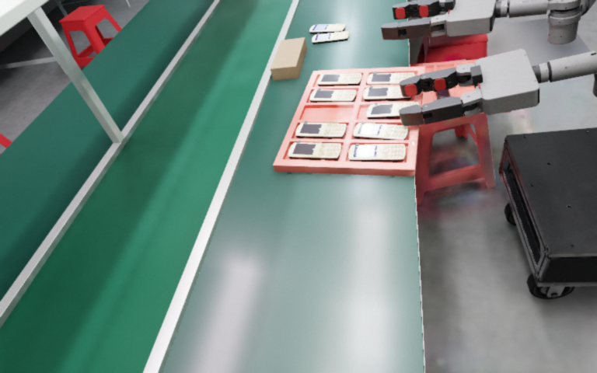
Prompt: From where this photo was taken, how far away is the red slotted tray at pixel (344, 166)? Report lengths in meters. Roughly is fine. Answer in a sentence.
Response: I'd estimate 1.0m.

Prompt: From where this photo was taken, how far away is the surface at (80, 203)? Report lengths in meters. Roughly is fine. Answer in a sentence.
Response: I'd estimate 1.1m.

Prompt: From where this photo was taken, how far away is the surface at (523, 110)? Report lengths in meters. Roughly is fine. Answer in a sentence.
Response: I'd estimate 2.2m.

